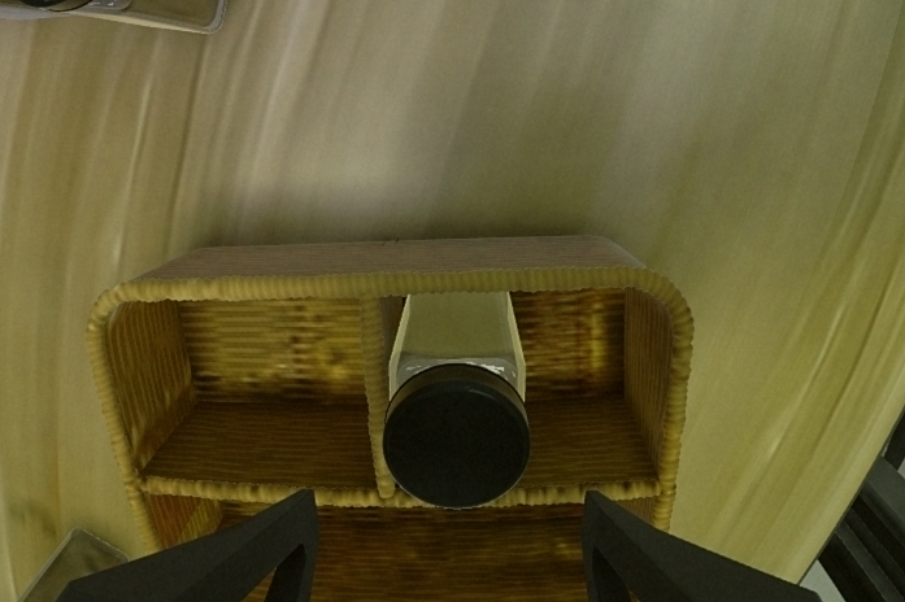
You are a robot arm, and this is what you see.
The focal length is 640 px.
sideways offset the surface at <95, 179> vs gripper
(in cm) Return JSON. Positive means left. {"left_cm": 17.1}
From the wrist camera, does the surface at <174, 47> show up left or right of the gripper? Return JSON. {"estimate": "left"}
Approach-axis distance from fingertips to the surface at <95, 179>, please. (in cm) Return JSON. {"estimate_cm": 14.2}
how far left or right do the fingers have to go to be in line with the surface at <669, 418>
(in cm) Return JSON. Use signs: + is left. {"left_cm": -7.3}
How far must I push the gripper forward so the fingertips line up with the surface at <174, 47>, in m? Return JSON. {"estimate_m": 0.143}
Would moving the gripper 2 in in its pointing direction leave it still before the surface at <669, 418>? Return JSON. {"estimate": true}
